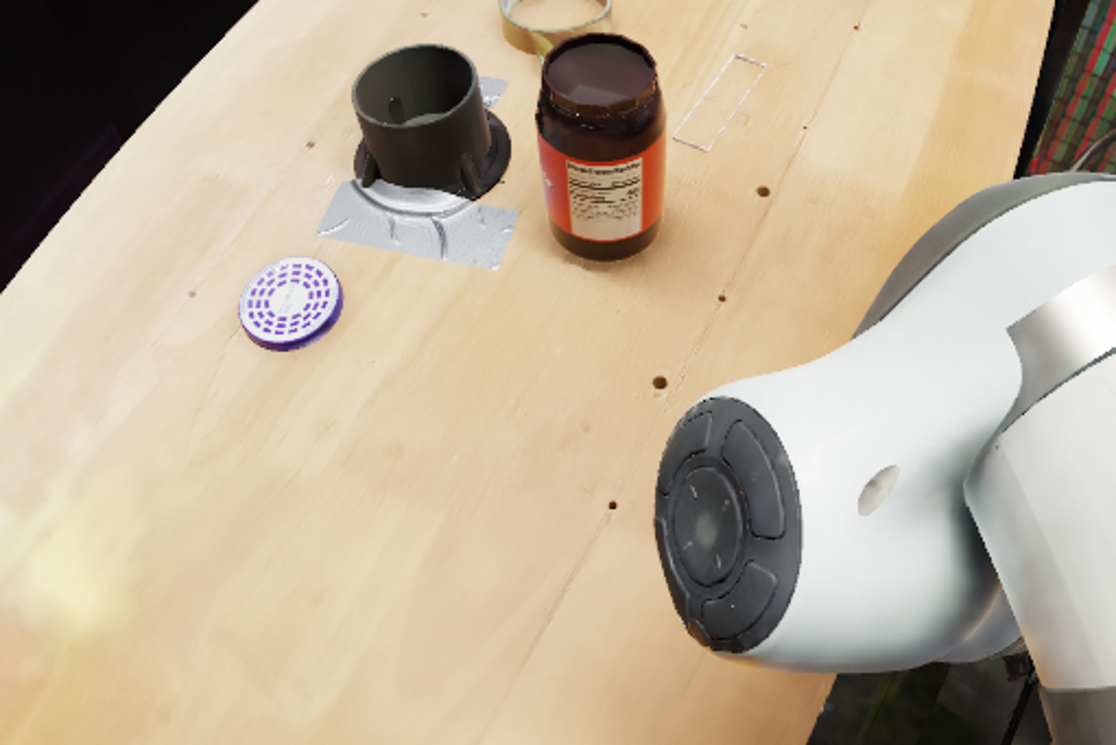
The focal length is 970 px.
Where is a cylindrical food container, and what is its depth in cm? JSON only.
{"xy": [612, 121], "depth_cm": 45.7}
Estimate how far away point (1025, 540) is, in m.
0.205
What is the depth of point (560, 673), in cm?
47.1
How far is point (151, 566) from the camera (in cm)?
52.1
